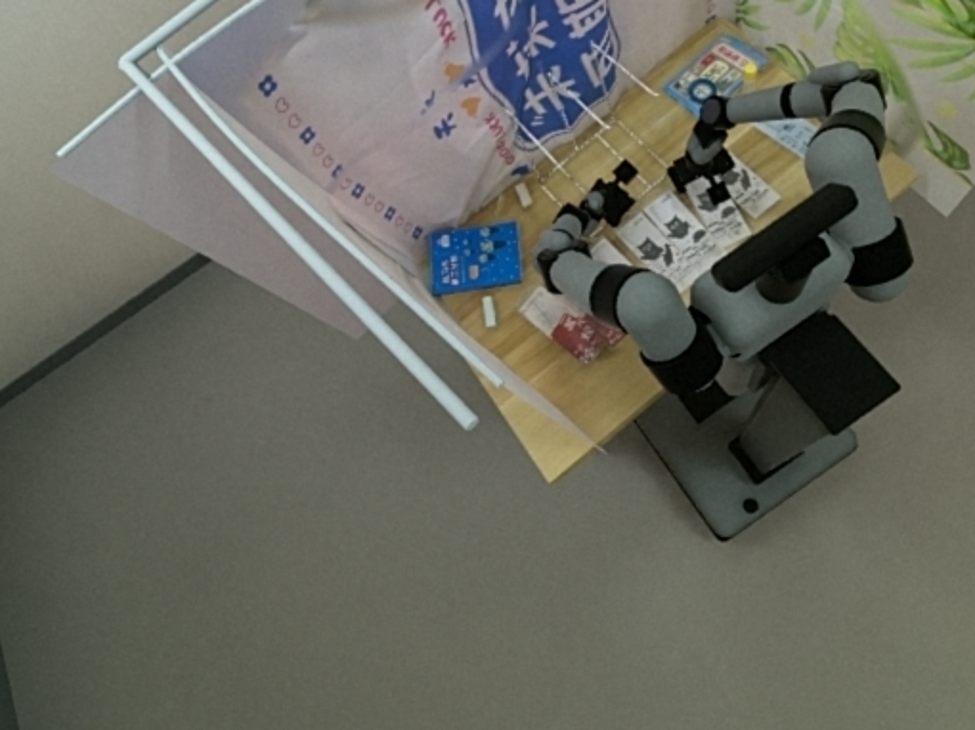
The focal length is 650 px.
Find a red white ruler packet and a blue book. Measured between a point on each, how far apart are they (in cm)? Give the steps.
Red white ruler packet: pixel (538, 306), depth ≈ 150.6 cm
Blue book: pixel (469, 260), depth ≈ 157.8 cm
Gap in the image plane ≈ 19.8 cm
Depth gap = 157.8 - 150.6 = 7.2 cm
Distance = √(gap in the image plane² + depth gap²) = √(19.8² + 7.2²) = 21.1 cm
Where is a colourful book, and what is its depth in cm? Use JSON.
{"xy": [708, 65], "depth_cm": 161.9}
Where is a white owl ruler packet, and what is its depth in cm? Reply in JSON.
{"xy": [675, 222], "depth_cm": 150.1}
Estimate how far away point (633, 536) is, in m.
1.991
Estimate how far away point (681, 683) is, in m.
1.837
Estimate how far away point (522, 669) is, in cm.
193.5
